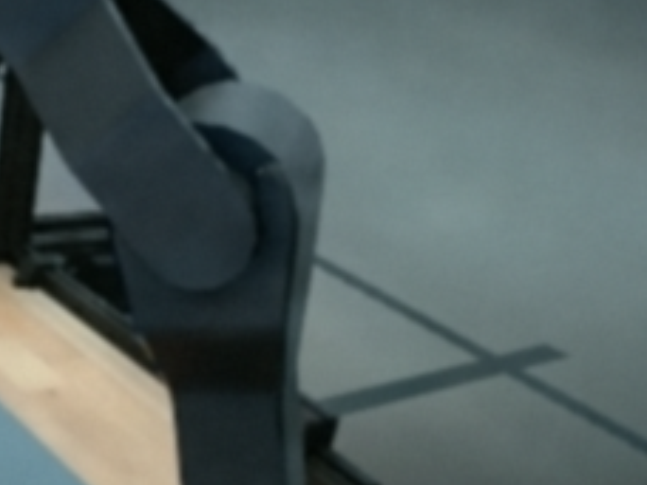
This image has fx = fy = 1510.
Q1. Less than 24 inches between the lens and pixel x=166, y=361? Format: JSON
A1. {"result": true}

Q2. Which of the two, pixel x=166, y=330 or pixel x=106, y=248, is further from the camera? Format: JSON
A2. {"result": "pixel x=106, y=248"}

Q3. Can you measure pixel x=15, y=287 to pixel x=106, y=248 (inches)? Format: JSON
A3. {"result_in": 5.9}

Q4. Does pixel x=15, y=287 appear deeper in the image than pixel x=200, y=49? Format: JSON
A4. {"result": true}

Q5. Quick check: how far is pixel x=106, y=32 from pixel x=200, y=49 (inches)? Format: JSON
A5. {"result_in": 2.7}

